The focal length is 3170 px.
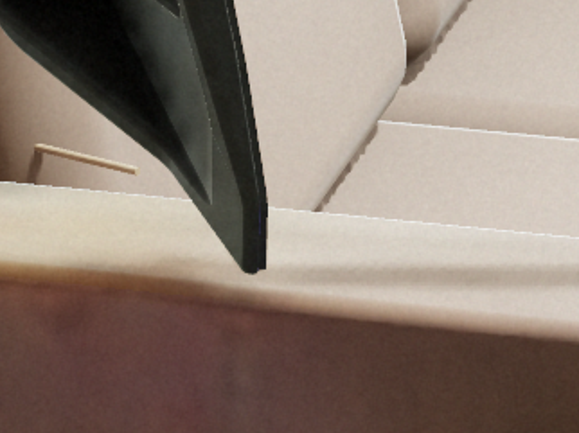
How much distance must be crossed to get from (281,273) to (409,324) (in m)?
0.086

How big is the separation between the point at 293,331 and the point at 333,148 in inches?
26.26

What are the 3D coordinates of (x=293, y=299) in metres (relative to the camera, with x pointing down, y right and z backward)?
(0.044, 0.002, -1.679)

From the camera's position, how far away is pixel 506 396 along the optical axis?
1661 millimetres

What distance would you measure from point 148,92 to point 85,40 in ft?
0.055

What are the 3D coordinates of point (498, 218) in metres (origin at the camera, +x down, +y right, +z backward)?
(0.001, 0.159, -2.402)

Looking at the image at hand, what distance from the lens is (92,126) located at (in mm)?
1903

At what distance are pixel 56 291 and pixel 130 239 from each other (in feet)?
0.223

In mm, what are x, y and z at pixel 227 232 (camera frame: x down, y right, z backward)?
(2, -8, -411)

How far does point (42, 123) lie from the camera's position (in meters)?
1.877

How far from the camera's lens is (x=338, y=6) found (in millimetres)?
2388

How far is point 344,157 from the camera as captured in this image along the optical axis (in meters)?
2.371

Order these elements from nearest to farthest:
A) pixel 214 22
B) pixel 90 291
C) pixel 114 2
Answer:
pixel 214 22
pixel 114 2
pixel 90 291

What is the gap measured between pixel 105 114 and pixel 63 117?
145.1 centimetres

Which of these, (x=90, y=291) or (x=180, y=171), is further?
(x=90, y=291)

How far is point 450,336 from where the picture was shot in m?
1.657

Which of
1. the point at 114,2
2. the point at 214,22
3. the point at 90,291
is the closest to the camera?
the point at 214,22

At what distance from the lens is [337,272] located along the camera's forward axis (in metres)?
1.713

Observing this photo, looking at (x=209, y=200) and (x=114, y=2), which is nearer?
(x=209, y=200)

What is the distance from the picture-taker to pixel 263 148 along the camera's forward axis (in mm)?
2186

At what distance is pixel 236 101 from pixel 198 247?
4.410 feet

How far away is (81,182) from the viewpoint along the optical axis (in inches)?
74.75
